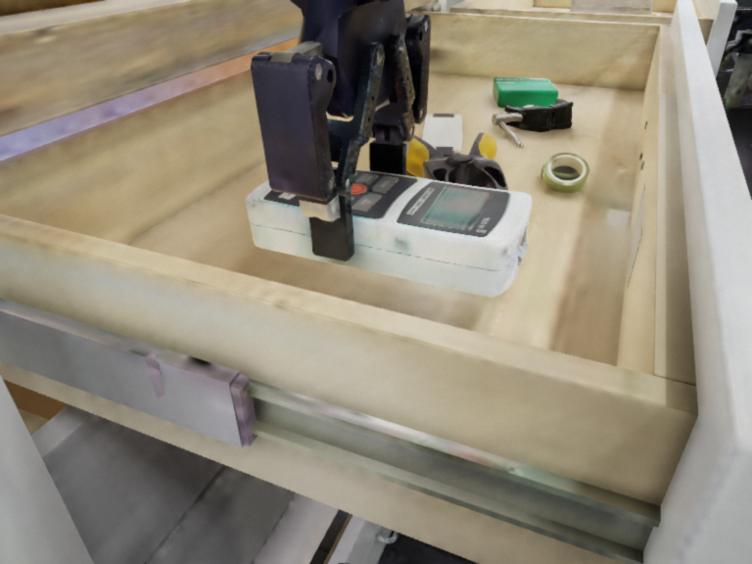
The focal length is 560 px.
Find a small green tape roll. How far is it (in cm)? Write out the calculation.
Pixel: (570, 187)
Edge pixels: (543, 172), (589, 172)
Apparent size = 589 − 543 = 46 px
True size ≈ 3.6 cm
Depth = focal length × true size / apparent size = 560 × 3.6 / 46 = 43.8 cm
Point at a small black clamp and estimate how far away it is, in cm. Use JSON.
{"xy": [552, 120], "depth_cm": 59.5}
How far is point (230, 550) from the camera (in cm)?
49.9
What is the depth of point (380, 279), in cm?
35.6
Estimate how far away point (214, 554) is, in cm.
47.5
